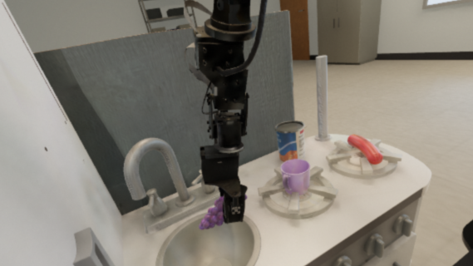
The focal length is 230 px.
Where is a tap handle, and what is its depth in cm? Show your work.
Pixel: (159, 204)
Edge pixels: (147, 191), (162, 215)
Apparent size = sqrt((162 - 147)^2 + (215 - 191)^2) = 28 px
Real size ≈ 5.2 cm
Depth = focal length * real size / apparent size = 230 * 5.2 / 28 = 42.7 cm
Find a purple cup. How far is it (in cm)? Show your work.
Pixel: (301, 170)
Edge pixels: (295, 158), (295, 192)
Apparent size = 192 - 158 = 34 px
Real size ≈ 6.2 cm
Depth = focal length * real size / apparent size = 230 * 6.2 / 34 = 41.9 cm
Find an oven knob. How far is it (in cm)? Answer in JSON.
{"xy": [376, 242], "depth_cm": 36.2}
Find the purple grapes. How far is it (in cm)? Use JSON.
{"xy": [207, 222], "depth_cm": 33.3}
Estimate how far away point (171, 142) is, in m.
0.516
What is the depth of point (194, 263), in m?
0.393
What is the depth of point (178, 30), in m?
0.437
